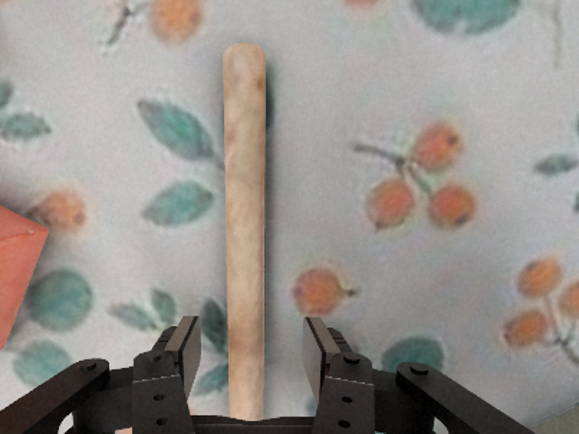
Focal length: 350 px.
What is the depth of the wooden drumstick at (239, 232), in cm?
15.7
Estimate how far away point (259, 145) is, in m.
0.143
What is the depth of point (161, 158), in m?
0.159
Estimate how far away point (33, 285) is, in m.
0.173
